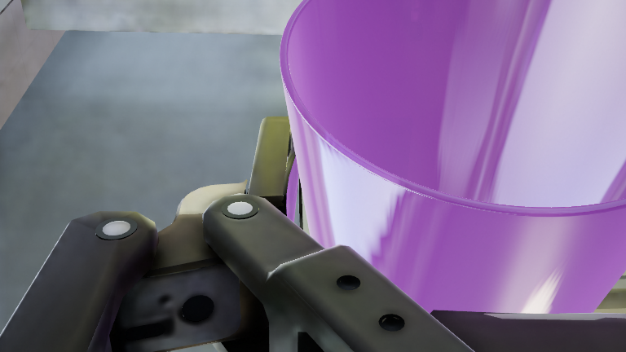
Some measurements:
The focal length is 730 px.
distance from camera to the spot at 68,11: 29.1 in
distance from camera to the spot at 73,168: 27.1 in
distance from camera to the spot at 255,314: 4.7 in
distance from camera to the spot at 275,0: 28.4 in
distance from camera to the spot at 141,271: 4.2 in
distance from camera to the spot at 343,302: 3.5 in
